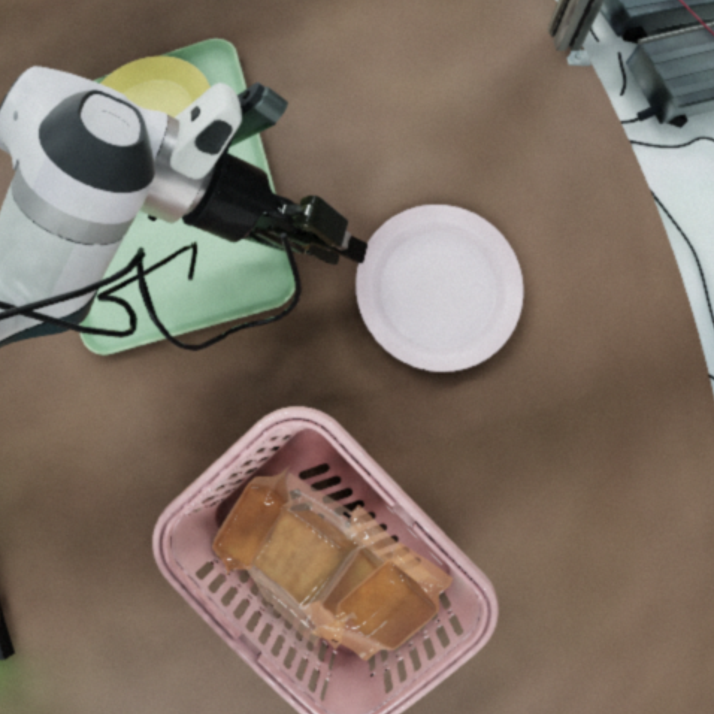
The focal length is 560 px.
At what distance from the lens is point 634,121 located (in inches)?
25.25

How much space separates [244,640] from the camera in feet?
1.45

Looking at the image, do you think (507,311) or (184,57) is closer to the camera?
(507,311)

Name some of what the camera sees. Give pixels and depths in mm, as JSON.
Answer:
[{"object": "white plate", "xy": [459, 277], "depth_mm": 616}, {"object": "bread pack", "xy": [286, 554], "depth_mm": 505}, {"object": "small pink basket", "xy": [354, 684], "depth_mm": 500}]

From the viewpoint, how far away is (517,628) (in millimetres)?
582

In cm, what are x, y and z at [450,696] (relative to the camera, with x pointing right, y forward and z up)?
(12.0, 57.4, -39.7)

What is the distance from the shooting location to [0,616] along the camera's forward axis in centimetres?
57.1

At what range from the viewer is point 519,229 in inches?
24.64

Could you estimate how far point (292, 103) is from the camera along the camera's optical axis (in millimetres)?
642

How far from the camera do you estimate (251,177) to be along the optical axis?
1.533 ft

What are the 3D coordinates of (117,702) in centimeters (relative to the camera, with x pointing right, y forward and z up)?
(-28.5, 57.0, -44.3)

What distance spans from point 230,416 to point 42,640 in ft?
1.30

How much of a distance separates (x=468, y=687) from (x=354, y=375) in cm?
39.4

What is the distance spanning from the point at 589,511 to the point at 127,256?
618 millimetres

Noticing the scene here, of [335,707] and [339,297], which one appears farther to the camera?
[339,297]

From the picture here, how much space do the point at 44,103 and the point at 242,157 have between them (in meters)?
0.32

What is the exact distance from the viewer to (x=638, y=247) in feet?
2.05

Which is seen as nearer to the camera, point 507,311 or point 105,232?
point 105,232
